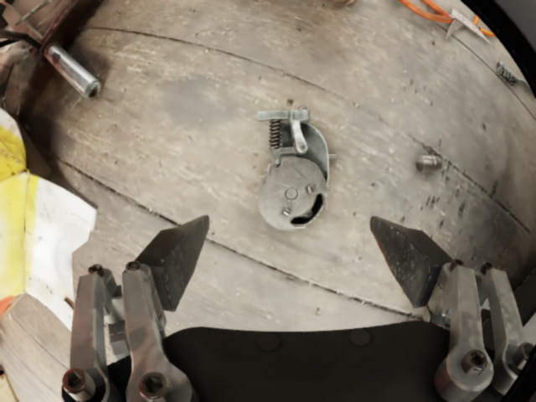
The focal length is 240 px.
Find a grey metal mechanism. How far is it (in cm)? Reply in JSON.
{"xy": [286, 200], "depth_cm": 18.8}
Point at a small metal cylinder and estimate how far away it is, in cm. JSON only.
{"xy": [429, 162], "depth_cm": 20.2}
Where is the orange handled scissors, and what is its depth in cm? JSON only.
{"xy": [464, 19], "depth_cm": 18.9}
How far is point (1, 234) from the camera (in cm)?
15.2
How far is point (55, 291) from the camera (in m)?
0.241
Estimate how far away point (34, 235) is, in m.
0.226
